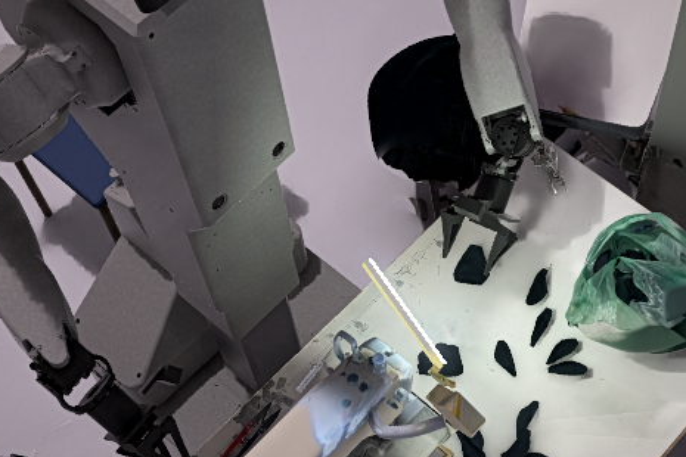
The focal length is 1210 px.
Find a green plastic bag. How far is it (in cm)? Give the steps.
Position in the image: (666, 285)
Edge pixels: (624, 351), (680, 227)
Span in pixels = sqrt((680 - 624)^2 + (351 - 227)^2) = 136 px
True span ≈ 21.5 cm
Distance = focal length * true span / span in pixels = 1210 * 21.5 / 136 = 191.3 cm
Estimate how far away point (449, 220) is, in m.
1.924
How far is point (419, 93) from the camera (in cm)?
266.2
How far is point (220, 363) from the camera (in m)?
2.477
